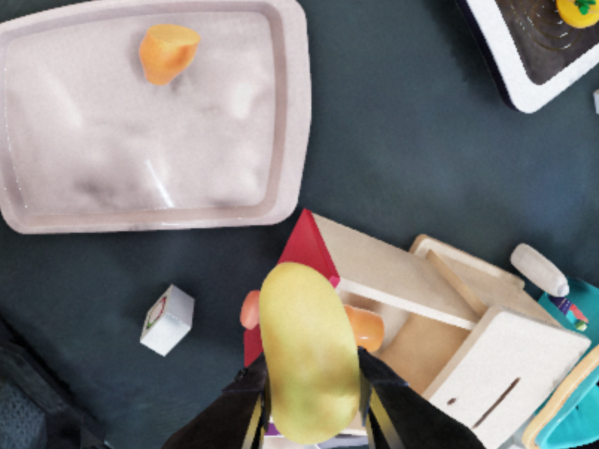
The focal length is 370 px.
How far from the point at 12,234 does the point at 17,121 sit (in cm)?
8.9

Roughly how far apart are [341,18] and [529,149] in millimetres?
192

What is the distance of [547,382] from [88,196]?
1.245 feet

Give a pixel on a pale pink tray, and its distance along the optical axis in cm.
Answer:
(237, 154), 23.2 cm

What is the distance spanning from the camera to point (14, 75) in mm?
179

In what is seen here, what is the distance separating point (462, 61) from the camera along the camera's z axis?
0.231 m

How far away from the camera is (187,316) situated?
0.245 metres

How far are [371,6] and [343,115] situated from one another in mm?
77

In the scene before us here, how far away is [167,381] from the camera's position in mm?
304

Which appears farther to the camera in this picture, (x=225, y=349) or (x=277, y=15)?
(x=225, y=349)

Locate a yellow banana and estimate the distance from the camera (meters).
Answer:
(306,316), 0.104 meters

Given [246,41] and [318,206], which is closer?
[246,41]

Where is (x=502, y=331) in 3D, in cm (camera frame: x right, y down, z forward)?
(12.2, 6.3, 19.1)

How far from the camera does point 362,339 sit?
0.253m

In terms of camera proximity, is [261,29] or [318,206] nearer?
[261,29]

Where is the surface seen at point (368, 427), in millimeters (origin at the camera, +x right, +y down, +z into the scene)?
(24, 70, 112)

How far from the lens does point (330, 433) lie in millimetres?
115

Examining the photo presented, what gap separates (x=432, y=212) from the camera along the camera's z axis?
0.277m

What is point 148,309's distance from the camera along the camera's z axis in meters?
0.270
